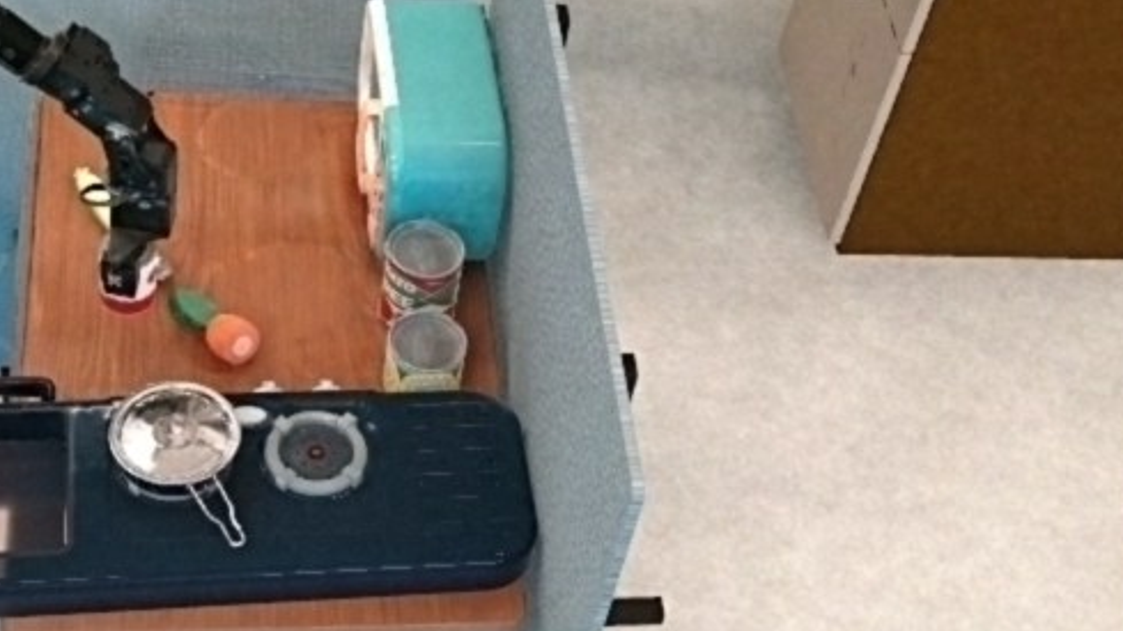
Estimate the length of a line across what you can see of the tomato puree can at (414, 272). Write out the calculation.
Physical span: about 6.4 cm
Opposite edges: (383, 270), (458, 276)
Span in the image = sqrt((458 - 383)^2 + (276 - 270)^2) = 75 px
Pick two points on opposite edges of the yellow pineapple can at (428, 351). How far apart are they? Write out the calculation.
Physical span: about 6.8 cm
Opposite edges: (385, 351), (466, 351)
Span in the image = 466 - 385 = 81 px
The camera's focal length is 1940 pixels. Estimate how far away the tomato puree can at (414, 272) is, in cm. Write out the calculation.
Distance = focal length * physical span / span in the image = 1940 * 6.4 / 75 = 165.5 cm
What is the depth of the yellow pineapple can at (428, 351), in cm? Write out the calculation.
Distance = focal length * physical span / span in the image = 1940 * 6.8 / 81 = 162.9 cm
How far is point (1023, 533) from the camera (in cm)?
257.5
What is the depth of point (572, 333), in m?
1.439
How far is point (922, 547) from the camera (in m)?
2.530
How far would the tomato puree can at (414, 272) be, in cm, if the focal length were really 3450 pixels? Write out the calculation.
Distance = focal length * physical span / span in the image = 3450 * 6.4 / 75 = 294.4 cm
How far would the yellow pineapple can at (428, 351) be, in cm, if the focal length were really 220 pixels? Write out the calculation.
Distance = focal length * physical span / span in the image = 220 * 6.8 / 81 = 18.5 cm
